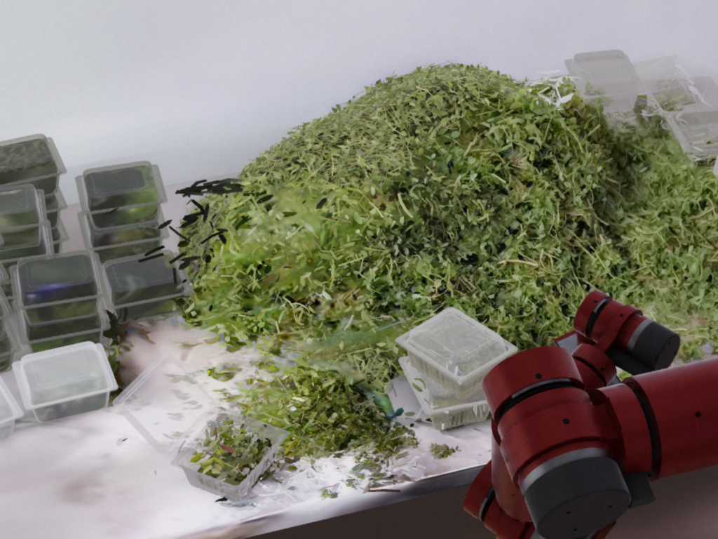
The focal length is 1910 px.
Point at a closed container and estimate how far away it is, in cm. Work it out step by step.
Location: (482, 346)
Endpoints: (433, 380), (474, 320)
Size in the image = sqrt((474 - 433)^2 + (380 - 320)^2) = 73 px
Actual size ≈ 10.0 cm
Distance = focal length * actual size / size in the image = 1910 * 10.0 / 73 = 261.6 cm
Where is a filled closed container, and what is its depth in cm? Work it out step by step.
Location: (129, 189)
Endpoints: (80, 201), (164, 188)
Size in the image = sqrt((164 - 80)^2 + (201 - 188)^2) = 85 px
Actual size ≈ 13.0 cm
Distance = focal length * actual size / size in the image = 1910 * 13.0 / 85 = 292.1 cm
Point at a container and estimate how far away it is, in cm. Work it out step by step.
Location: (40, 375)
Endpoints: (20, 392), (112, 370)
Size in the image = sqrt((112 - 20)^2 + (392 - 370)^2) = 95 px
Actual size ≈ 12.9 cm
Distance = focal length * actual size / size in the image = 1910 * 12.9 / 95 = 259.4 cm
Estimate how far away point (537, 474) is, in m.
1.847
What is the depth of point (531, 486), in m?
1.851
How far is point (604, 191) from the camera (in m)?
2.942
